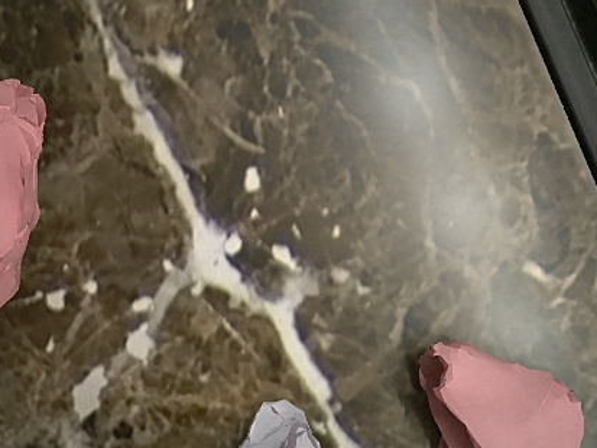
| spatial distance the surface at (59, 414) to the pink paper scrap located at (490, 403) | 117 mm |
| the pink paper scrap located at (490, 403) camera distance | 151 mm |
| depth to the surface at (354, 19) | 167 mm |
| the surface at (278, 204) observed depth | 165 mm |
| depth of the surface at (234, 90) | 164 mm |
